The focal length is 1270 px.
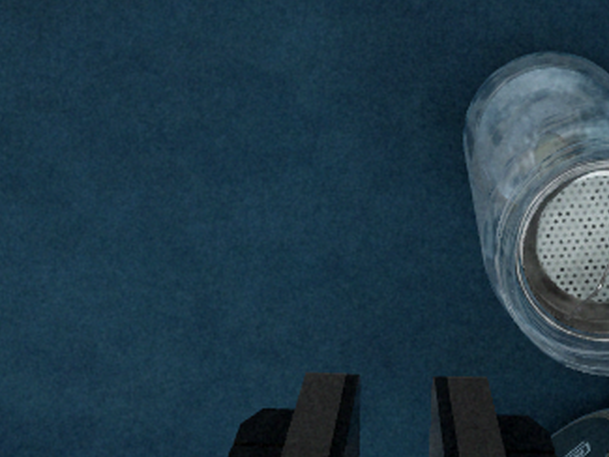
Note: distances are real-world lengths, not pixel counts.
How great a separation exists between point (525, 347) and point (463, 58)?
4.83 inches

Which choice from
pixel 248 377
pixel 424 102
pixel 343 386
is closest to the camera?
pixel 343 386

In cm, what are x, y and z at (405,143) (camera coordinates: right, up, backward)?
(4.0, 3.4, -50.5)

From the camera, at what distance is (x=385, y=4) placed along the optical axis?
49.2cm

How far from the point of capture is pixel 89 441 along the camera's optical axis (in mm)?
550

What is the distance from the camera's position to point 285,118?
0.507 meters

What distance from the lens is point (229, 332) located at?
53.2 cm

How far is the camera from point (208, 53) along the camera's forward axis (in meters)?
0.503

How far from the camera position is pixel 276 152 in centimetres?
51.1

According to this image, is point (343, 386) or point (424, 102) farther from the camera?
point (424, 102)

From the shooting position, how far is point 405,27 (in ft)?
1.619

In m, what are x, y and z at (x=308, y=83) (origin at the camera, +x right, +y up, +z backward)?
(0.002, 0.057, -0.502)

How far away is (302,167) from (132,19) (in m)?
0.087

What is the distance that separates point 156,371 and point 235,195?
84mm

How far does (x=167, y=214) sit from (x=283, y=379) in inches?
3.32

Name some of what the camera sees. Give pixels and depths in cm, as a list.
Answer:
- clear bottle [523,156]: 33.9 cm

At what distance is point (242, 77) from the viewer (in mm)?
504
